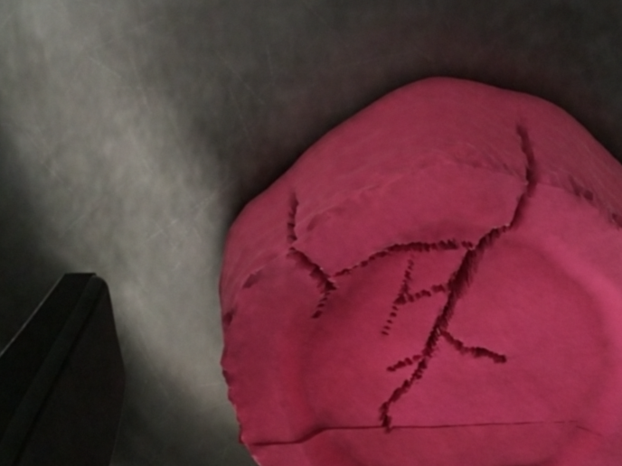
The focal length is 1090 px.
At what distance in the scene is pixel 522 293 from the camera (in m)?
0.15

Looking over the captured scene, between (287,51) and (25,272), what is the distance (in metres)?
0.06

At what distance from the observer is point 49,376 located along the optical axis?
133 millimetres

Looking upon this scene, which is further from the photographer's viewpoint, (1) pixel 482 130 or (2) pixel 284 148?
(2) pixel 284 148

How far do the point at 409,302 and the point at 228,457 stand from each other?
5.6 cm

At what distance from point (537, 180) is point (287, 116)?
0.140 feet

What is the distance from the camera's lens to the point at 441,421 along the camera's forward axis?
0.525 feet

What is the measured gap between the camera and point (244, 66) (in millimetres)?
163

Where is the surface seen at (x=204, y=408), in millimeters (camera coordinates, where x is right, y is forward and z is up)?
(-18, 187, -30)

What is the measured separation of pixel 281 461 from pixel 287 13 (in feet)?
0.21

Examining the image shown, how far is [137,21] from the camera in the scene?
0.527ft

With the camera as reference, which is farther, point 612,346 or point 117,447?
point 117,447

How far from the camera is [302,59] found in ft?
0.53

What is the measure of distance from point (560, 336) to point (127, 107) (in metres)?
0.07

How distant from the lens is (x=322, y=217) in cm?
14.1

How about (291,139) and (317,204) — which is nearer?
(317,204)

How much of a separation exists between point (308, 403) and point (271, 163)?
1.47 inches

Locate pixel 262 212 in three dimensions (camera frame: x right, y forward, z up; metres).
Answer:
(-0.007, 0.163, 0.003)

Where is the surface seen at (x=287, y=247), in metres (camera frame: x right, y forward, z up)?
(-0.003, 0.146, -0.002)

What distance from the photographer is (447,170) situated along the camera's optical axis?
138 millimetres

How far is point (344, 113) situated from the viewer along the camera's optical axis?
16.5 centimetres
